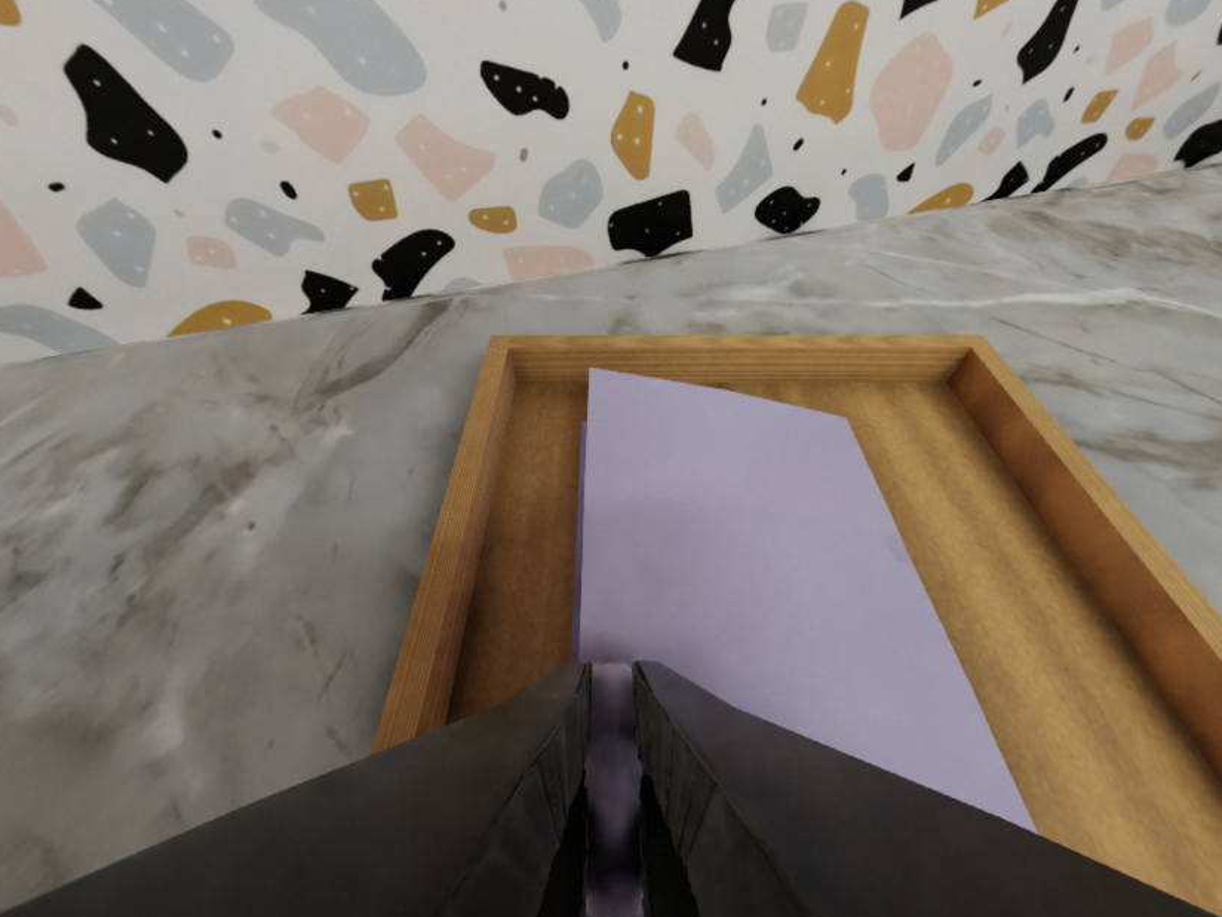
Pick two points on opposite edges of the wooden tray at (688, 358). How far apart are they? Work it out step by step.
Real span ≈ 17.3 cm
Opposite edges: (511, 359), (962, 358)
Span in pixels = sqrt((962 - 511)^2 + (359 - 358)^2) = 451 px
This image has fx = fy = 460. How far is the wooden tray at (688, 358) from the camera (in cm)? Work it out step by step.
Distance from the camera = focal length * real span / span in pixels = 460 * 17.3 / 451 = 17.6 cm
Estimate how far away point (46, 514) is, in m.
0.16
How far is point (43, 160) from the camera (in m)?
0.19
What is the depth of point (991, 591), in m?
0.13
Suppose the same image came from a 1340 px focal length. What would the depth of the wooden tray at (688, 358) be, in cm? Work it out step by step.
Distance from the camera = focal length * real span / span in pixels = 1340 * 17.3 / 451 = 51.4 cm
